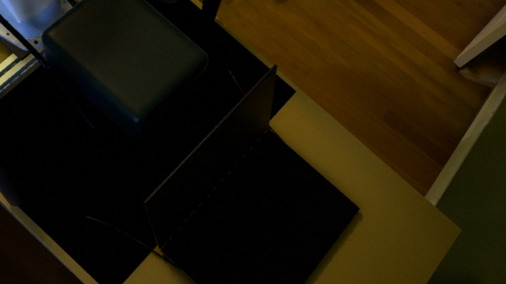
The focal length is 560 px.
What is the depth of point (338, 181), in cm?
119.4
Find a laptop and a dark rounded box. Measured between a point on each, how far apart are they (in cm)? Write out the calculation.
Laptop: pixel (280, 245), depth ≈ 110.6 cm
Dark rounded box: pixel (124, 41), depth ≈ 108.3 cm
Gap across the image ≈ 50.2 cm
Depth gap = 110.6 - 108.3 = 2.3 cm
Straight-line distance = sqrt(gap across the image^2 + depth gap^2) = sqrt(50.2^2 + 2.3^2) = 50.3 cm
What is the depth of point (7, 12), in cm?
107.4
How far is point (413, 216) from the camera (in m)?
1.195
